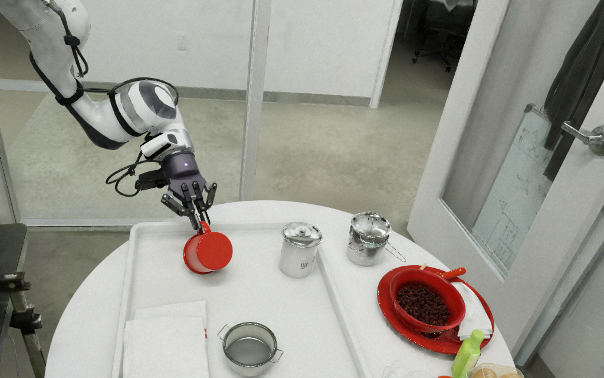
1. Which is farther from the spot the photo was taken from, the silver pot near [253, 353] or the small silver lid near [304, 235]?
The small silver lid.
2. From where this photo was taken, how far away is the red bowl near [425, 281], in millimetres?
~1039 mm.
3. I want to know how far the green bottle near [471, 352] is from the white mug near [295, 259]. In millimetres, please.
~399 mm.
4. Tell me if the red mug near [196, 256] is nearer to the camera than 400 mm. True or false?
False.
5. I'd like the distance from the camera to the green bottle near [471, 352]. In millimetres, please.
~833 mm.
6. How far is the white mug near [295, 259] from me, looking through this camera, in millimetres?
~1018 mm.
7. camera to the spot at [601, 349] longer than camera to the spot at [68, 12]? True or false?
True.
